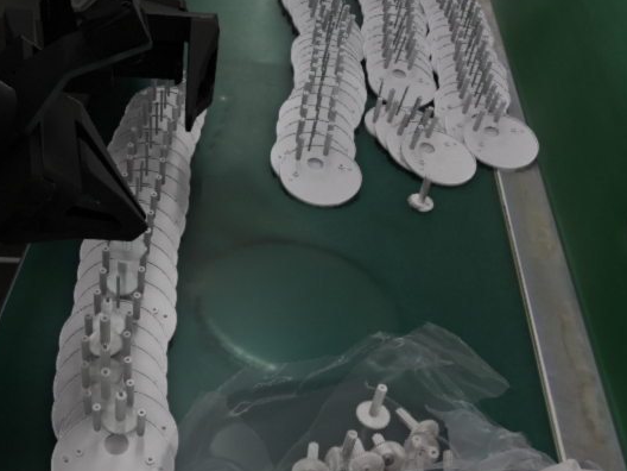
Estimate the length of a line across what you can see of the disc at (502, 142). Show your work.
True size ≈ 5.9 cm
Edge pixels: (478, 114), (523, 167)
Size in the image = sqrt((523 - 478)^2 + (167 - 114)^2) = 70 px
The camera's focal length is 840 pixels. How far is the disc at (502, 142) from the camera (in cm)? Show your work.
Depth = focal length * true size / size in the image = 840 * 5.9 / 70 = 70.8 cm
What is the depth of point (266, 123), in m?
0.719
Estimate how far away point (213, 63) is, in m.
0.604
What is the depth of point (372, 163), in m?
0.695
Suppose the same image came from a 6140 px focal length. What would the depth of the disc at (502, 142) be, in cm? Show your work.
Depth = focal length * true size / size in the image = 6140 * 5.9 / 70 = 517.5 cm
